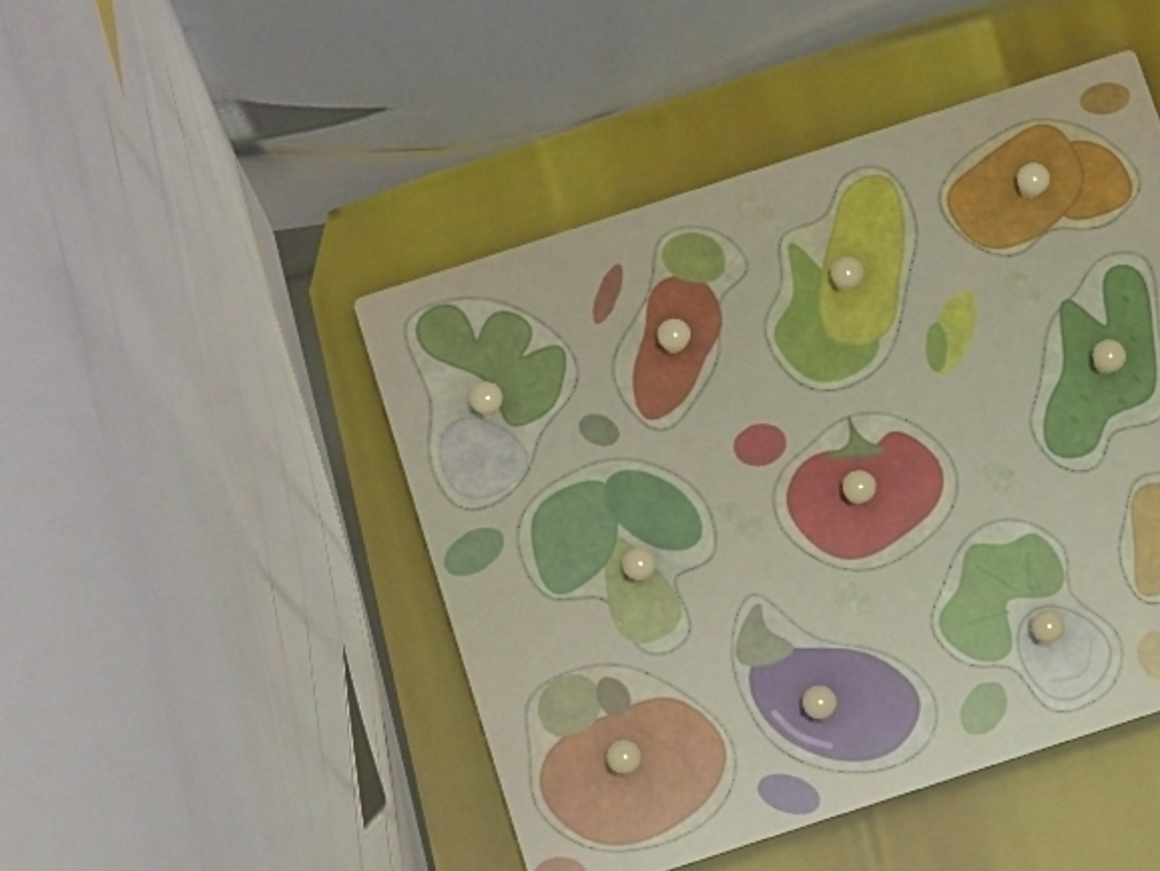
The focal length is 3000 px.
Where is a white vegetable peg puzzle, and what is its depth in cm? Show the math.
Position in the image: (958, 312)
Opposite edges: (745, 172), (941, 782)
Apparent span = √((941 - 745)² + (782 - 172)²) = 641 px
Physical span ≈ 22.9 cm
Depth = focal length × physical span / apparent span = 3000 × 22.9 / 641 = 107.2 cm
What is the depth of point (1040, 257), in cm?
106.8
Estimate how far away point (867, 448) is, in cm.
105.2
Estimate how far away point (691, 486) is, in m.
1.05
